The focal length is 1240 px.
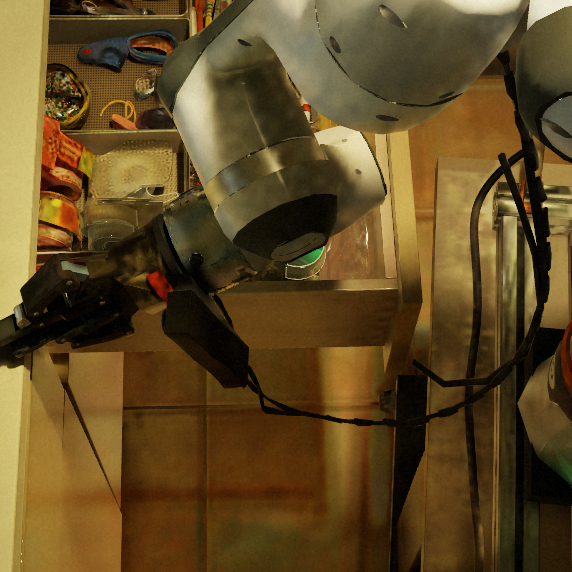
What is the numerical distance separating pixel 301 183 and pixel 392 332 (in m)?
0.407

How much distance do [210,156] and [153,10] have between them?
25.33 inches

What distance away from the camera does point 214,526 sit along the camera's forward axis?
1994mm

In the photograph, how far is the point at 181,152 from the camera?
143.9 centimetres

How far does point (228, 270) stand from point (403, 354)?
35.3cm

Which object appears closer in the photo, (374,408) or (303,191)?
(303,191)

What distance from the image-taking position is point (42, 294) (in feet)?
3.357

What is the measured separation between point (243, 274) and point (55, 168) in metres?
0.410

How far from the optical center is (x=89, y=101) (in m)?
1.433

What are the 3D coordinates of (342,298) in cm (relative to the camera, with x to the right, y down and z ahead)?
(5.7, 1.3, 124.4)

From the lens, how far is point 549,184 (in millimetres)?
1373

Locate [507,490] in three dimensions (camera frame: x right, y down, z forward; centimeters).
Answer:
(21.2, 19.6, 118.7)

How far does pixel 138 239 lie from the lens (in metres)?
1.043

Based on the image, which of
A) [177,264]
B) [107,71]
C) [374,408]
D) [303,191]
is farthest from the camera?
[374,408]

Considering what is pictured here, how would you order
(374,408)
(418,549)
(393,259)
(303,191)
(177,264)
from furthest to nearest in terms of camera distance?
1. (374,408)
2. (418,549)
3. (393,259)
4. (177,264)
5. (303,191)

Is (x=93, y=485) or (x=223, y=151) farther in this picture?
(x=93, y=485)

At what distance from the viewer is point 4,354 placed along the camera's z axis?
3.669 ft

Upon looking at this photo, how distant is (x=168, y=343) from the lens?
1.340 meters

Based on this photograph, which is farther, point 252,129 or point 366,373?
point 366,373

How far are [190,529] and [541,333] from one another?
36.51 inches

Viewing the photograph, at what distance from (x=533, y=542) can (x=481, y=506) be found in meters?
0.073

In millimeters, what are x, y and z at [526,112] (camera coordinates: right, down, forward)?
(116, -84, 603)

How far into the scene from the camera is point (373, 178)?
100.1cm
